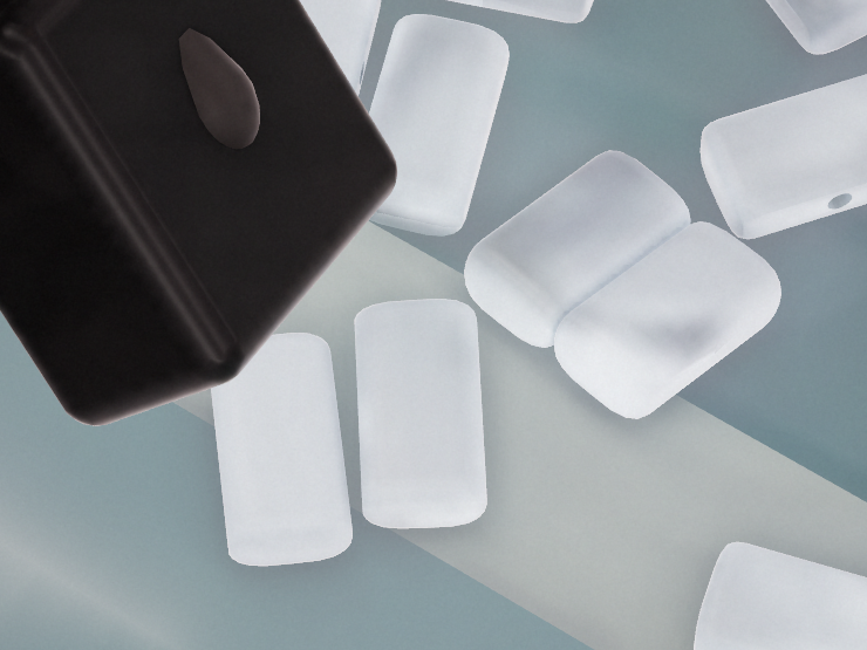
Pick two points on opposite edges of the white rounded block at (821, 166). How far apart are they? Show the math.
Physical span ≈ 1.9 cm
Endpoints: (800, 95), (836, 213)
Span in pixels = √((836 - 800)² + (213 - 95)²) = 123 px
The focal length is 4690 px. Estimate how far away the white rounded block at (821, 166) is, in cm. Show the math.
Depth = focal length × physical span / span in pixels = 4690 × 1.9 / 123 = 72.4 cm
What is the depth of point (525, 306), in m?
0.683
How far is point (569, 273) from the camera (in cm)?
68.4
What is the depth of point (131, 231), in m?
0.442
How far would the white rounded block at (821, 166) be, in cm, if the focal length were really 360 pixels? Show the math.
Depth = focal length × physical span / span in pixels = 360 × 1.9 / 123 = 5.6 cm
